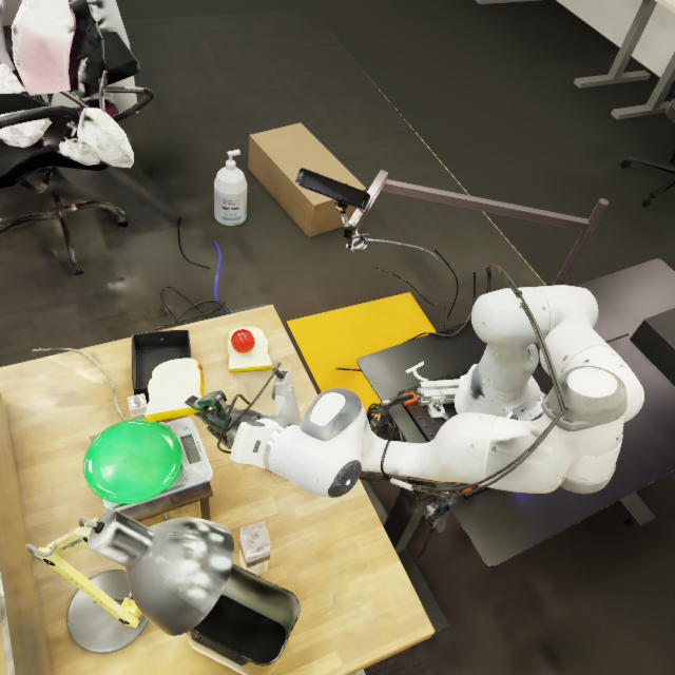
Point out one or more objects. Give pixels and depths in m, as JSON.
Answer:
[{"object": "white container", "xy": [233, 208], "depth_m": 2.922}, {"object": "bread slice", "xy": [174, 380], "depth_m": 1.213}, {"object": "clear rectangular container", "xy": [258, 540], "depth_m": 1.157}, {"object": "desk lamp", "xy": [172, 567], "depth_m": 0.799}, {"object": "green plate", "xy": [143, 460], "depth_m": 1.191}, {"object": "small dark brown stand", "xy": [157, 508], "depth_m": 1.173}]

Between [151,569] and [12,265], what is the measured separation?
7.410 ft

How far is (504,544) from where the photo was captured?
1.37m

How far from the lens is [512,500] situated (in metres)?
1.44

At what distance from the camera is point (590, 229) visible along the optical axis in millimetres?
1604

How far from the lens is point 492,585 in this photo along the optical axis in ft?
6.72

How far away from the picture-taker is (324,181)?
53.60 inches

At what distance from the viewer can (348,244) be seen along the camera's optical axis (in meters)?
1.42

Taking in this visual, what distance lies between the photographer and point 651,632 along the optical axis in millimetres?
2018

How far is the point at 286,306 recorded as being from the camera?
8.905ft

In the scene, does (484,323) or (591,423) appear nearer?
(591,423)

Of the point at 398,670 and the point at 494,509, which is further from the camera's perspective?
the point at 398,670

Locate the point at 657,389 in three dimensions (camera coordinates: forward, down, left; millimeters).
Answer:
(1715, 141, -864)

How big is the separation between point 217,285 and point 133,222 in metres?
0.56

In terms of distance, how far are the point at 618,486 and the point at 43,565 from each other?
126.3 cm

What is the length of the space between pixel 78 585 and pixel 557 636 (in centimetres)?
153.5

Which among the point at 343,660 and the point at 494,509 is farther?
the point at 494,509

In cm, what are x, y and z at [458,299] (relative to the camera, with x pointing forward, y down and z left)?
(288.0, -17.4, -54.7)
